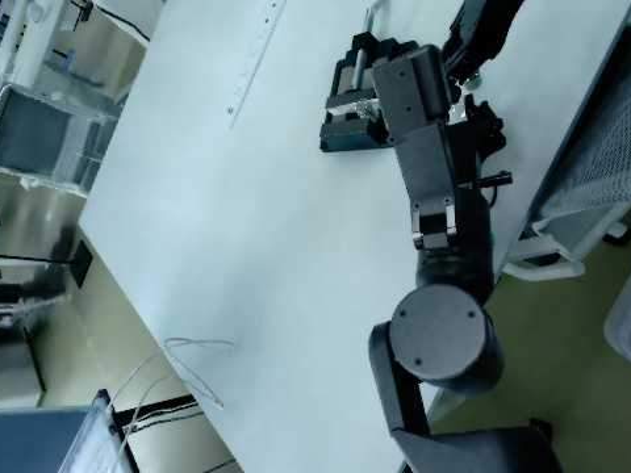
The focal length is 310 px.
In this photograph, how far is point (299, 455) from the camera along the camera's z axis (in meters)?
0.41

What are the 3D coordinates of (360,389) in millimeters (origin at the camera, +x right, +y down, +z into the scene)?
(58, 186, 374)

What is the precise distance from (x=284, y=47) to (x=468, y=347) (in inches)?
24.67

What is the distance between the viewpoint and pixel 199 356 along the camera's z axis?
0.58 metres

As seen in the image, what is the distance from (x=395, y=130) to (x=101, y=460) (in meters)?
0.62

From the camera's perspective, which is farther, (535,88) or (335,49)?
(335,49)

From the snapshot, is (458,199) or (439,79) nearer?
(439,79)

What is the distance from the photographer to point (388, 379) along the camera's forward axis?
19.2cm

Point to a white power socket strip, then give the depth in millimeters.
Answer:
[225, 118], 682 millimeters

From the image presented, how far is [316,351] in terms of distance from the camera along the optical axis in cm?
42.6

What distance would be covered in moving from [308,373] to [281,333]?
0.241 feet

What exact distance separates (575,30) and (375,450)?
0.50m

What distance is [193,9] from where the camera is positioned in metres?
0.90

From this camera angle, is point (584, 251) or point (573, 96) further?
point (584, 251)

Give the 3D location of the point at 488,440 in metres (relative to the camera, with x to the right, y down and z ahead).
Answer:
(0.087, 0.102, 0.146)

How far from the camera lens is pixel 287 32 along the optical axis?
23.98 inches

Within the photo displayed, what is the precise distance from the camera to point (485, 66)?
34.9cm

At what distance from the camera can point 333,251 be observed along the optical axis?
17.32 inches
